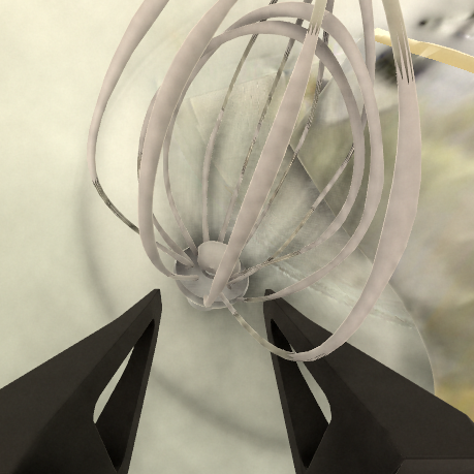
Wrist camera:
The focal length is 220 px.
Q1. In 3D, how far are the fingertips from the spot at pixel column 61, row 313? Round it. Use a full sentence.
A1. The distance separating the spot at pixel column 61, row 313 from the fingertips is 10 cm.

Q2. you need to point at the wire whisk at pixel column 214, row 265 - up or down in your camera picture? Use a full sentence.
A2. For the jaws to point directly at the wire whisk, the camera frame direction is up.

